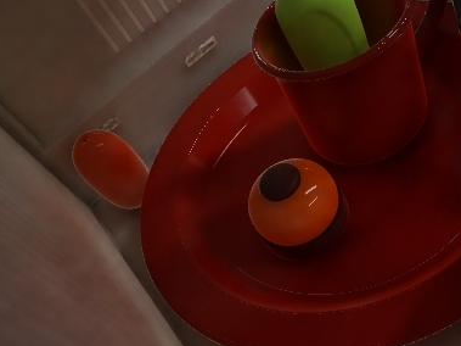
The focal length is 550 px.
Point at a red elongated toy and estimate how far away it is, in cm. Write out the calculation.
Location: (89, 154)
Edges: (92, 188), (132, 148)
Apparent size = √((132 − 92)² + (188 − 148)²) = 57 px
Physical size ≈ 3.7 cm
Depth = focal length × physical size ÷ apparent size = 550 × 3.7 ÷ 57 = 35.7 cm
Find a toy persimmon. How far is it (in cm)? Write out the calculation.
Location: (292, 208)
Edges: (267, 169), (327, 249)
Apparent size = √((327 − 267)² + (249 − 169)²) = 100 px
Physical size ≈ 5.5 cm
Depth = focal length × physical size ÷ apparent size = 550 × 5.5 ÷ 100 = 30.2 cm
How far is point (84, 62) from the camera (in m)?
0.368
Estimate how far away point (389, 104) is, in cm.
29.6
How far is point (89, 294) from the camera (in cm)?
22.1
